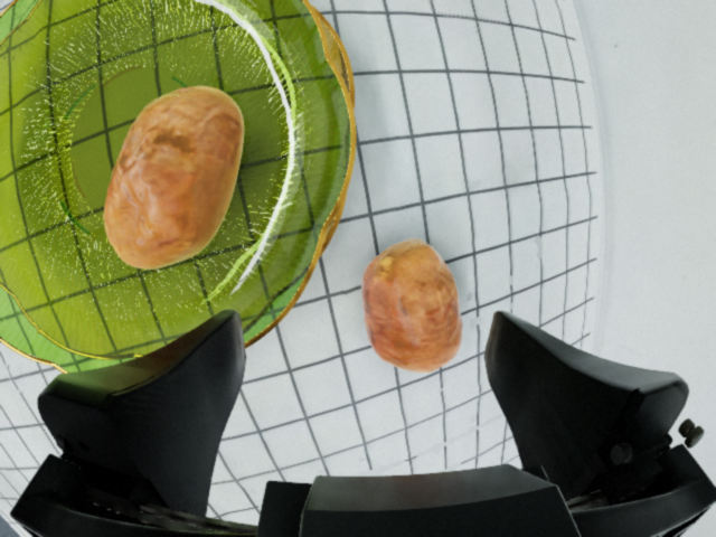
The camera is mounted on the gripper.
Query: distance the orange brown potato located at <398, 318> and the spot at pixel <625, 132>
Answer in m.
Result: 0.307
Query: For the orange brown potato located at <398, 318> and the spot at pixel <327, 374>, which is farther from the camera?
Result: spot at pixel <327, 374>
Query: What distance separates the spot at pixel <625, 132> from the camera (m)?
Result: 0.253
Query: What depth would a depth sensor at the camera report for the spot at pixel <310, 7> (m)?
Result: 0.140
